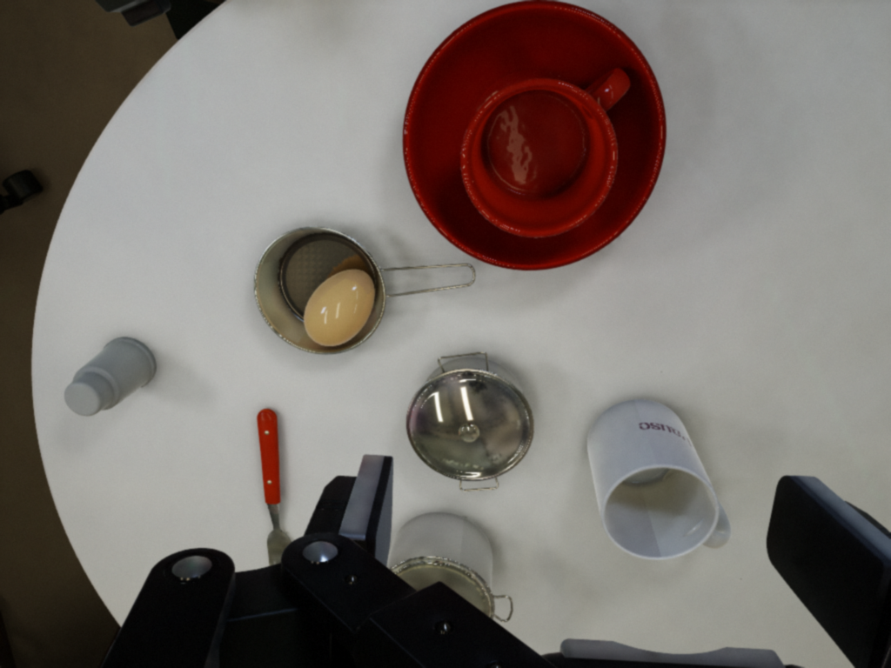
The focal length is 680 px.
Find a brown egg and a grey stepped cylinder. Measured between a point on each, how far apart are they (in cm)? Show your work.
Brown egg: at (345, 297), depth ≈ 48.8 cm
Grey stepped cylinder: at (89, 390), depth ≈ 50.4 cm
Difference in the image plane ≈ 20.4 cm
Depth difference = 50.4 - 48.8 = 1.6 cm
Total distance = √(difference in the image plane² + depth difference²) = √(20.4² + 1.6²) = 20.5 cm
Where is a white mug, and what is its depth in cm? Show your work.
Pixel: (644, 435)
Opposite edges: (609, 407), (681, 556)
Size in the image = √((681 - 609)² + (556 - 407)²) = 165 px
Physical size ≈ 12.1 cm
Depth = focal length · physical size / size in the image = 680 · 12.1 / 165 = 49.9 cm
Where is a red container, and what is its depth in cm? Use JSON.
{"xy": [510, 171], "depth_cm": 48.0}
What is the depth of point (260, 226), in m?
0.52
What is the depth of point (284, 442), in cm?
59.0
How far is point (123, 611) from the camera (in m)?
0.68
